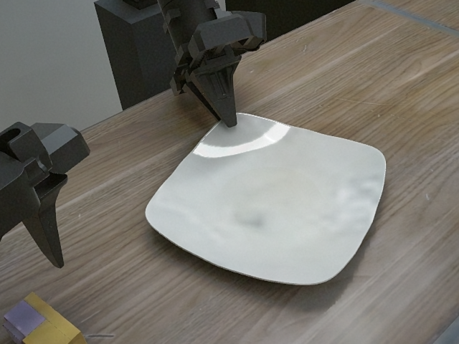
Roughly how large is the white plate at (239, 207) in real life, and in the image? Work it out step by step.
Real size: about 21.2 cm
Opposite edges: (171, 174), (369, 226)
Apparent size = sqrt((369 - 171)^2 + (226 - 174)^2) = 205 px
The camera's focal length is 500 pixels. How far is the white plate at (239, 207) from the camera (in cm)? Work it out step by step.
Distance from the camera = focal length * real size / apparent size = 500 * 21.2 / 205 = 51.7 cm
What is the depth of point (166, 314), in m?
0.431
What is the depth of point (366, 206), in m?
0.485
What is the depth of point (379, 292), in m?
0.431
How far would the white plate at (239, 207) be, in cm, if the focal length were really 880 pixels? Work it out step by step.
Distance from the camera = focal length * real size / apparent size = 880 * 21.2 / 205 = 91.0 cm
